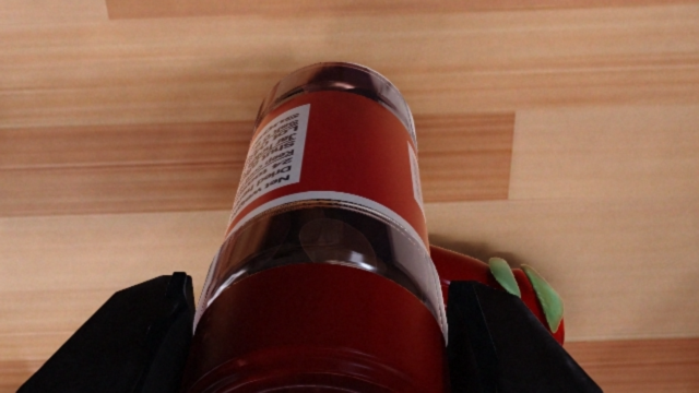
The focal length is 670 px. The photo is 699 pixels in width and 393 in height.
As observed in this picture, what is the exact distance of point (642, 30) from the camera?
0.188 m

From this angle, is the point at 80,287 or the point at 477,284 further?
the point at 80,287

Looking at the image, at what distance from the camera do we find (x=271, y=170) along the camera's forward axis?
13.1 centimetres

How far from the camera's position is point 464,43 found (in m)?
0.190

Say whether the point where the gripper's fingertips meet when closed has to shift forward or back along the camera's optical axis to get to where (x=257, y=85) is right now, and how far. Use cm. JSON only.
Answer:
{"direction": "forward", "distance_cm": 7.3}

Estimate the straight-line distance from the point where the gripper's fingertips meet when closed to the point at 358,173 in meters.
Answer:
0.030

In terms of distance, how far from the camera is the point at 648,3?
0.185 meters

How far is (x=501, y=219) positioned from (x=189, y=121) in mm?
103

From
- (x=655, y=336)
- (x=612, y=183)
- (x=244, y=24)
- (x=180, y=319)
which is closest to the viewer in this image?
(x=180, y=319)

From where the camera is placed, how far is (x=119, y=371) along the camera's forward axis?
0.092 meters

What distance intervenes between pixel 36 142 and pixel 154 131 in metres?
0.036

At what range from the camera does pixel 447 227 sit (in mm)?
218

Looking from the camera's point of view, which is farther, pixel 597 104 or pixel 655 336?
pixel 655 336

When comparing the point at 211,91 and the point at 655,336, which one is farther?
the point at 655,336

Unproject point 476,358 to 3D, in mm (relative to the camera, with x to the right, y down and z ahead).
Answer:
(18, 23, 95)

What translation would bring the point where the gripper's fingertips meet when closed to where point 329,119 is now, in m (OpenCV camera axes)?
(0.001, -0.041, 0.022)

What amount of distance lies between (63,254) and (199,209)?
1.96 inches

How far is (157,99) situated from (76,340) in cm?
11.0

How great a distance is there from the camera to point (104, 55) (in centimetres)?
19.0

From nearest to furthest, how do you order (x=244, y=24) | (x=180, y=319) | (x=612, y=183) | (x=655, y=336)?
(x=180, y=319) < (x=244, y=24) < (x=612, y=183) < (x=655, y=336)

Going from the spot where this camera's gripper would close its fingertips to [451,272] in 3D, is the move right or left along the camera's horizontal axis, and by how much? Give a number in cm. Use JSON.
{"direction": "right", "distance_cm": 3.6}

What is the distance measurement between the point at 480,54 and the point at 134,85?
0.101 metres

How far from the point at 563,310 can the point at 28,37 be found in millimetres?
179

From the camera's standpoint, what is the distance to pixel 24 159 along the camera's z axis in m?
0.205

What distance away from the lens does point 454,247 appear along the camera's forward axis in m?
0.221

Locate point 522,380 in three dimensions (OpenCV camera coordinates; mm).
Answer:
(23, 25, 90)

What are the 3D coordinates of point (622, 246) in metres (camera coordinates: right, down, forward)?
(0.091, 0.017, 0.222)
